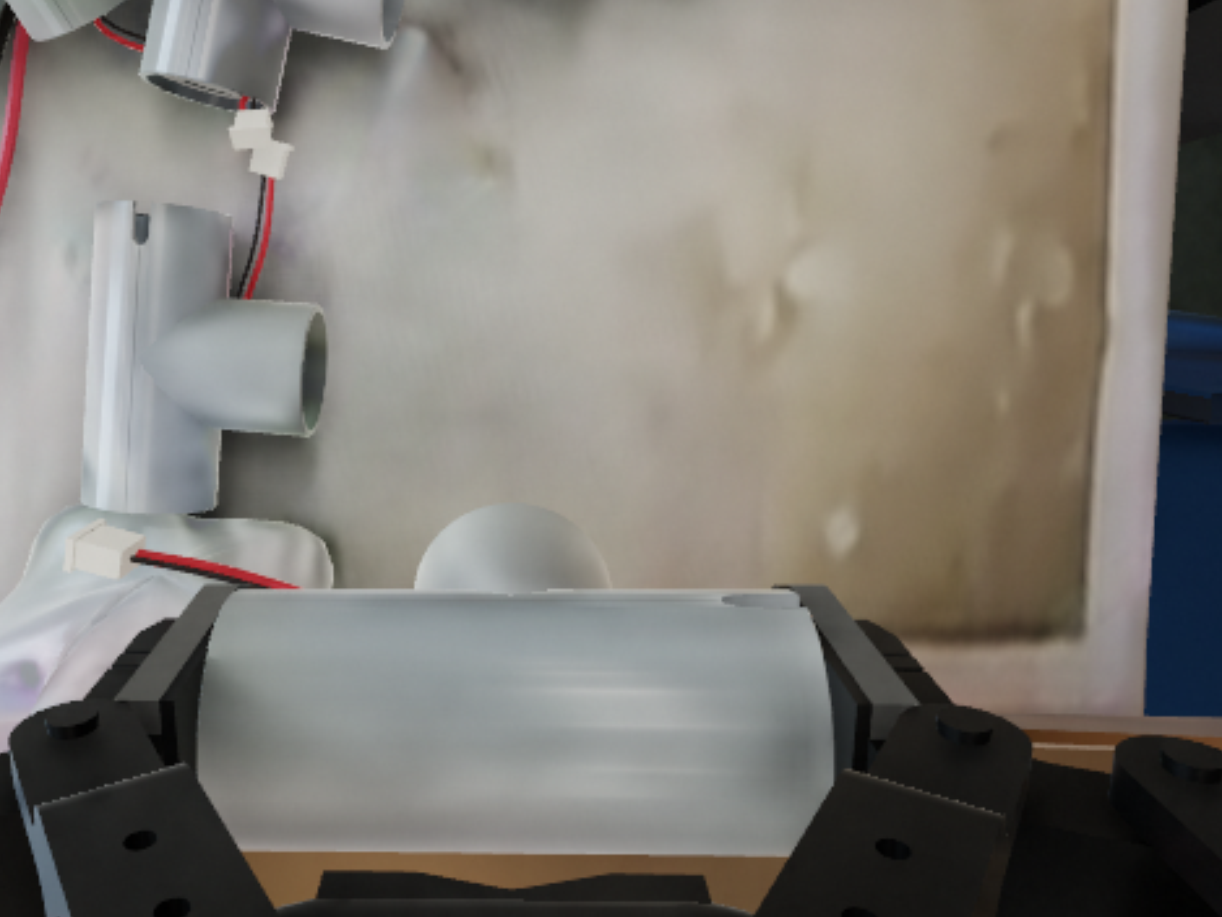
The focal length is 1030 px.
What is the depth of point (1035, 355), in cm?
26.4
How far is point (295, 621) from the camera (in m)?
0.126
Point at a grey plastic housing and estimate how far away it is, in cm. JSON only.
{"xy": [676, 720], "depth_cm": 11.7}
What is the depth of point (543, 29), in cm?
26.3
